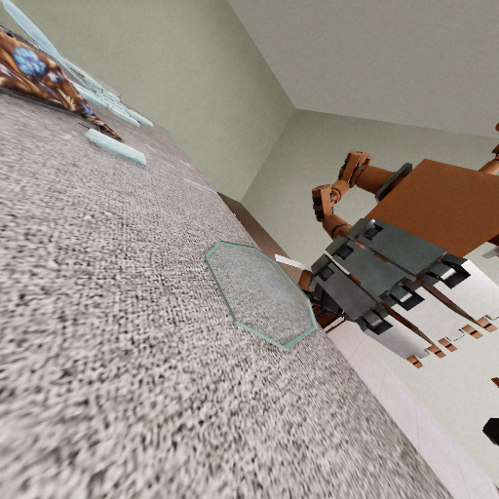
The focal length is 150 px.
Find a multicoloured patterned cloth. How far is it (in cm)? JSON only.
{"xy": [30, 83], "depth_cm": 20.5}
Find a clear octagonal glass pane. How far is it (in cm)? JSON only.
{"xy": [281, 301], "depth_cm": 17.6}
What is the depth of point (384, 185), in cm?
62.9
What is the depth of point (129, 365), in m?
0.071
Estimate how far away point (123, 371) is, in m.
0.069
